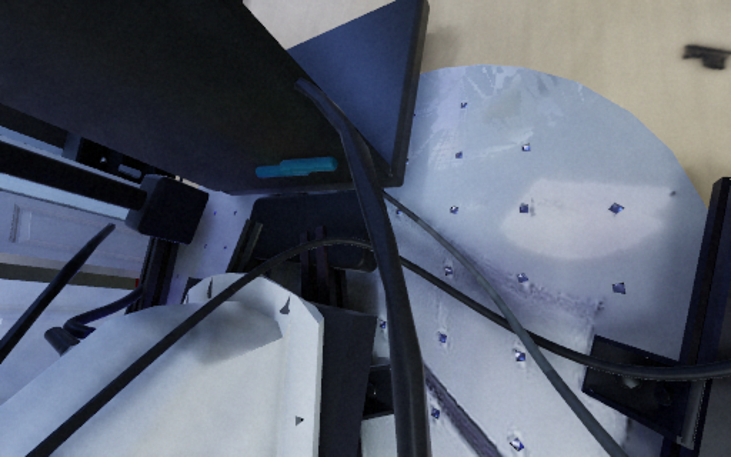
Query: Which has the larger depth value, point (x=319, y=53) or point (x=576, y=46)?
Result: Point (x=319, y=53)
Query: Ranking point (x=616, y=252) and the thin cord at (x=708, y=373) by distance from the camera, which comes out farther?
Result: Point (x=616, y=252)
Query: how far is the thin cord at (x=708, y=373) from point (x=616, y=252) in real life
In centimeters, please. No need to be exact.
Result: 6 cm
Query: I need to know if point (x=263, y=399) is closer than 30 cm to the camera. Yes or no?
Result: Yes
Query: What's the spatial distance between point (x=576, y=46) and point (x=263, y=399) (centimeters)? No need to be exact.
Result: 28 cm
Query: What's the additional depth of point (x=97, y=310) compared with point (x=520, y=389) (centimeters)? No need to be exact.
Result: 12 cm
